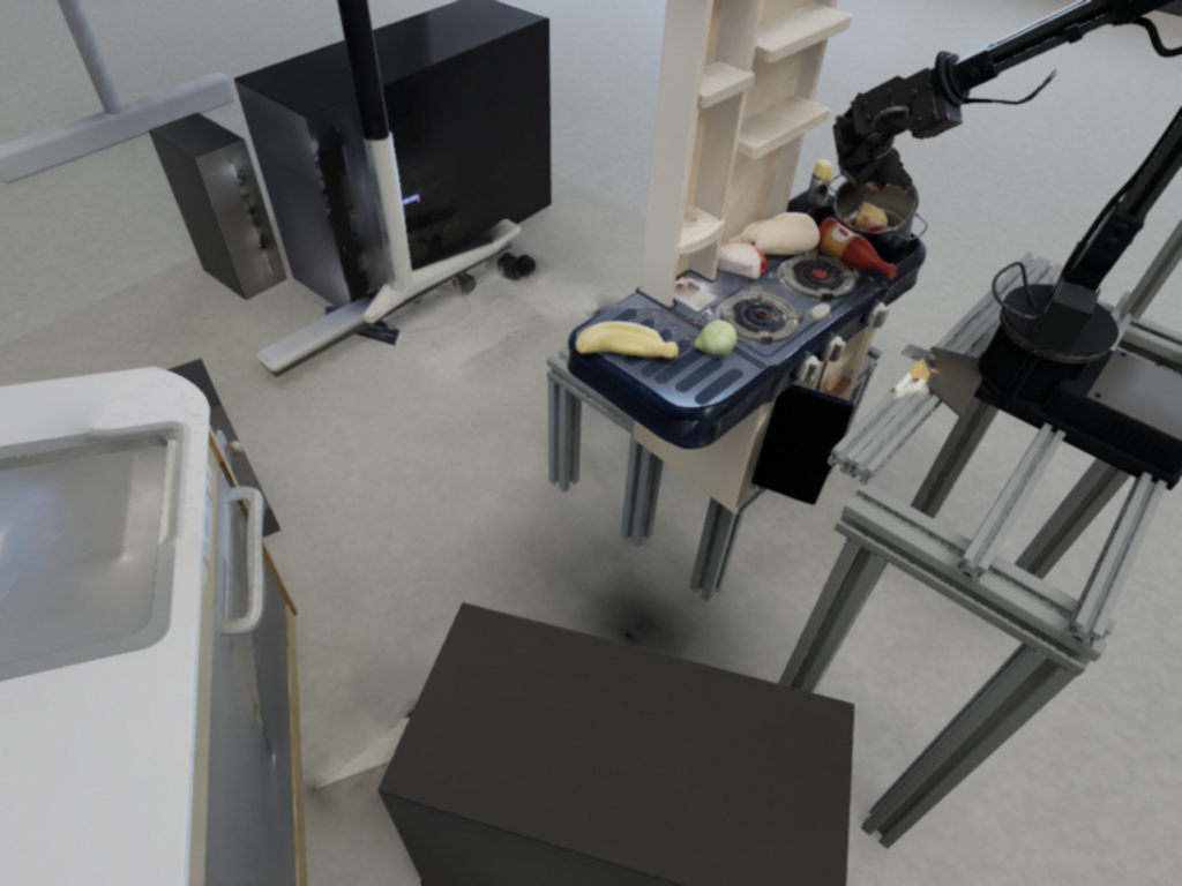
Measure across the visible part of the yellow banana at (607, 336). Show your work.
Physical size: about 8.4 cm
Opposite edges: (578, 335), (662, 340)
Apparent size = sqrt((662 - 578)^2 + (340 - 335)^2) = 84 px
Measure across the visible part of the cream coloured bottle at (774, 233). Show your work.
Physical size: about 8.8 cm
Opposite edges: (741, 233), (819, 233)
Apparent size = 819 - 741 = 78 px
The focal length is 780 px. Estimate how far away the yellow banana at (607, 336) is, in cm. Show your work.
Depth = focal length * physical size / apparent size = 780 * 8.4 / 84 = 78.0 cm
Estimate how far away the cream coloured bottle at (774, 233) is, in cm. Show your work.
Depth = focal length * physical size / apparent size = 780 * 8.8 / 78 = 88.0 cm
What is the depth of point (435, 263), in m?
1.659
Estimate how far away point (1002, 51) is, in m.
0.612
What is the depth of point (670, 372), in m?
0.782
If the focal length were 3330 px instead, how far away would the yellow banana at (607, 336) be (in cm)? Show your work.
Depth = focal length * physical size / apparent size = 3330 * 8.4 / 84 = 333.0 cm
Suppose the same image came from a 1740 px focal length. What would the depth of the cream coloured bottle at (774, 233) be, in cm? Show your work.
Depth = focal length * physical size / apparent size = 1740 * 8.8 / 78 = 196.3 cm
